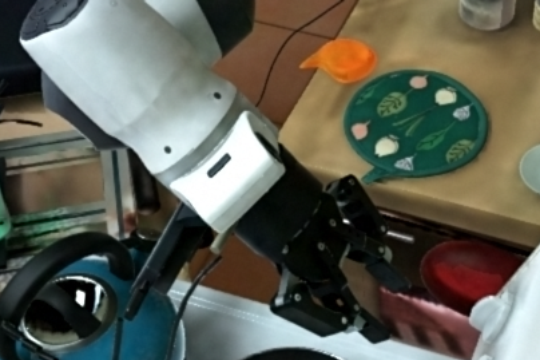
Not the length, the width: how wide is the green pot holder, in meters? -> 0.19 m
